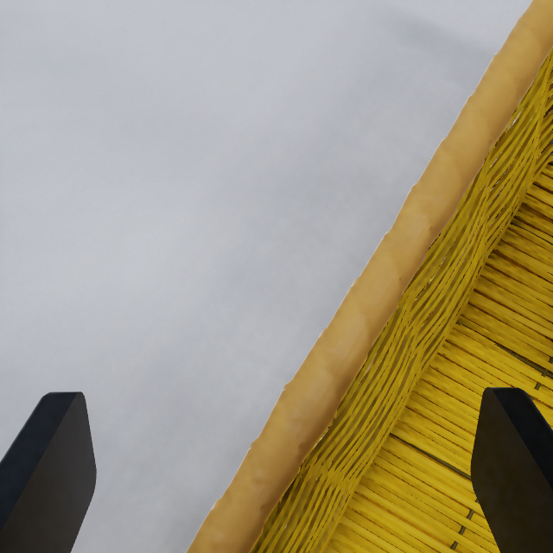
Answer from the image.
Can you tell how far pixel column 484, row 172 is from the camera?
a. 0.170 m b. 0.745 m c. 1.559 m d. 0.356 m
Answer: a. 0.170 m
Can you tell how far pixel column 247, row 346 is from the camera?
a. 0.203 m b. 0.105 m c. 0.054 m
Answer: a. 0.203 m
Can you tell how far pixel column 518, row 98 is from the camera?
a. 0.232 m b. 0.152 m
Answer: b. 0.152 m
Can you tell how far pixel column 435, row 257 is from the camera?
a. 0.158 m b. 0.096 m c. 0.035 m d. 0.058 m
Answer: a. 0.158 m
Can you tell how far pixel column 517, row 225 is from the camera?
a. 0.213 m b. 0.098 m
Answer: a. 0.213 m
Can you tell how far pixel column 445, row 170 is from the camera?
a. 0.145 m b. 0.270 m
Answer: a. 0.145 m
